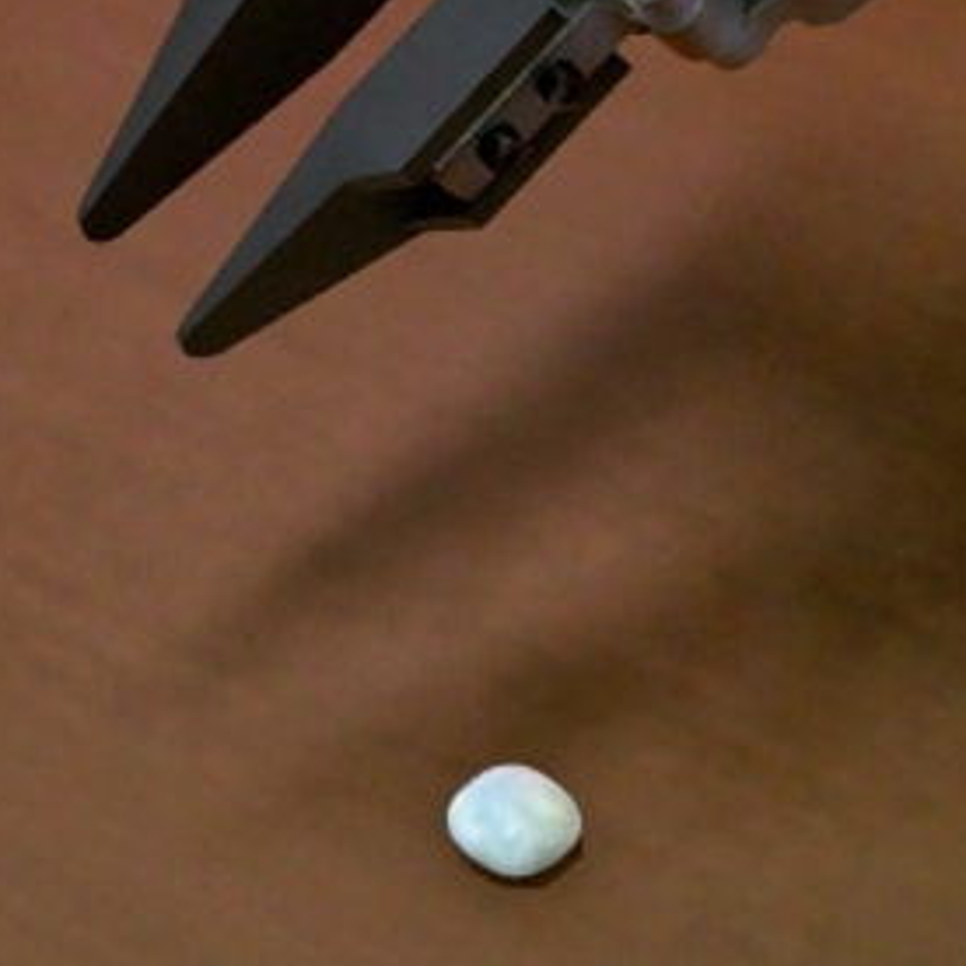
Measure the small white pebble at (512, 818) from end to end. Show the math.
Actual size ≈ 1.4 cm
Opposite edges: (474, 780), (554, 860)
Size in the image = √((554 − 474)² + (860 − 780)²) = 113 px
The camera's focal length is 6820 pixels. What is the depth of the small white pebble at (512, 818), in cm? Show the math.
Distance = focal length × actual size / size in the image = 6820 × 1.4 / 113 = 84.5 cm
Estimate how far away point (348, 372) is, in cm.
89.4
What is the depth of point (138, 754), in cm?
84.6
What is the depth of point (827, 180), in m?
0.92
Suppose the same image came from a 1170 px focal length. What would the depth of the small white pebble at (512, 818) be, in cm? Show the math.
Distance = focal length × actual size / size in the image = 1170 × 1.4 / 113 = 14.5 cm
